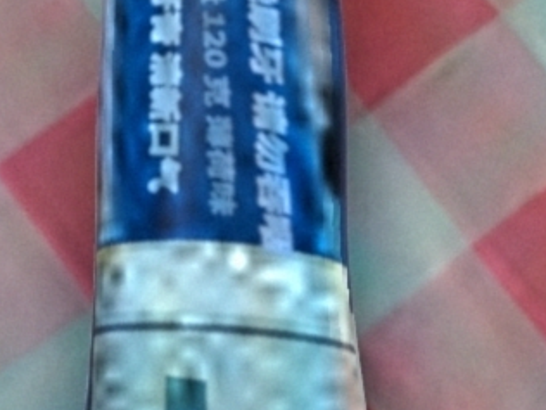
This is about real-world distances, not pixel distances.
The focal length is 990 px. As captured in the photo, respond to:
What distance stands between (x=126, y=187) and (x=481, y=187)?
65 mm

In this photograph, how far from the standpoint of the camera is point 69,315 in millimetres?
164

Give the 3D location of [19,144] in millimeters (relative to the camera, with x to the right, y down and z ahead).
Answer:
(-44, -11, 171)

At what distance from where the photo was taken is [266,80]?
13.9 centimetres

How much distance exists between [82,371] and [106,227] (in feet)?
0.101

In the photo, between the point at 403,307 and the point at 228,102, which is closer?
the point at 228,102

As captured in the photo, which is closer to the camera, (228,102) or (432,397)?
(228,102)

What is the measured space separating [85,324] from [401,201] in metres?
0.058

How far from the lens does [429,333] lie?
0.165 m

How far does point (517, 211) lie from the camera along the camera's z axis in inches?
6.73

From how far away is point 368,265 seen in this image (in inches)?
6.60

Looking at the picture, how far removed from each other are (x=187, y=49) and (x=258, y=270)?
3.3cm

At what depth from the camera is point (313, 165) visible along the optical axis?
14.2 cm

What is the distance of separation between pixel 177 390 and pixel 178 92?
4.1 cm

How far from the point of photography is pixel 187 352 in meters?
0.136

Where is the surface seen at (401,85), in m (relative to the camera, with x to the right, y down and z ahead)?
(0.023, -0.021, 0.176)

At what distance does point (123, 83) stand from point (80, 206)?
3.4 cm

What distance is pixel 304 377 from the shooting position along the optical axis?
0.138 meters

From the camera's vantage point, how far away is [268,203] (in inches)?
5.44

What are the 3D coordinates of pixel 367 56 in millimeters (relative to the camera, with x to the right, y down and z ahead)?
(17, -27, 178)
